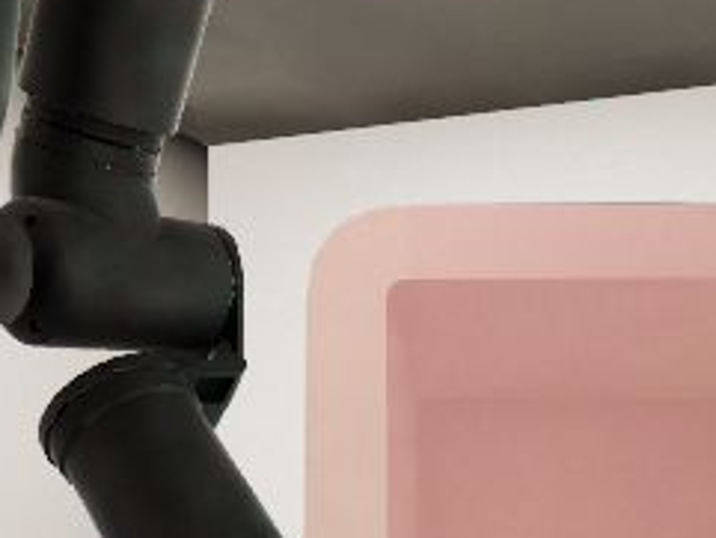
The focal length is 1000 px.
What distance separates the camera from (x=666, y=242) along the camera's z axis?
0.447 ft

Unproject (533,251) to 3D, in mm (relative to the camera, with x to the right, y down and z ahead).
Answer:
(24, -2, 136)

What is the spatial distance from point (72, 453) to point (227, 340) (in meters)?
0.116

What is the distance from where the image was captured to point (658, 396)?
209 mm

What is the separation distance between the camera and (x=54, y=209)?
50.7 centimetres

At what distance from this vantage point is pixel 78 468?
48.7cm

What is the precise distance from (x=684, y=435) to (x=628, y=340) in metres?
0.055

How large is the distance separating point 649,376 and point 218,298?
394mm

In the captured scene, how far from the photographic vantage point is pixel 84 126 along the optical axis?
526mm

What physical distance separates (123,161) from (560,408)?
37.7 centimetres

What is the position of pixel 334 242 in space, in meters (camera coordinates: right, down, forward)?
(-0.003, -0.003, 0.138)

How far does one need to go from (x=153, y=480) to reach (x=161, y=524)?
23 millimetres

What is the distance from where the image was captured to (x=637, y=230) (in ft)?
0.448

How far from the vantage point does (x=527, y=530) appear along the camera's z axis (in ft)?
0.671

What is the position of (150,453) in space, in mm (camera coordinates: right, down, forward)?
(-99, 88, 472)

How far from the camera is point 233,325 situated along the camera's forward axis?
57.0 cm

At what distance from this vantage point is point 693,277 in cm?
13.5
